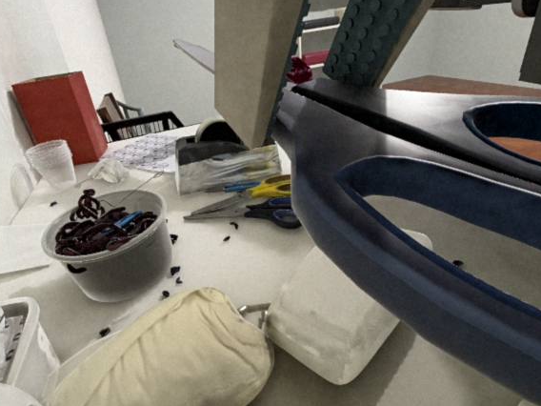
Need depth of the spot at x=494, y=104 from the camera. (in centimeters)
8.5

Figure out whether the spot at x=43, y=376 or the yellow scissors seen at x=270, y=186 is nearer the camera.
spot at x=43, y=376

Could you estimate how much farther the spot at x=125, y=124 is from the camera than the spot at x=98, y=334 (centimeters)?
90.5

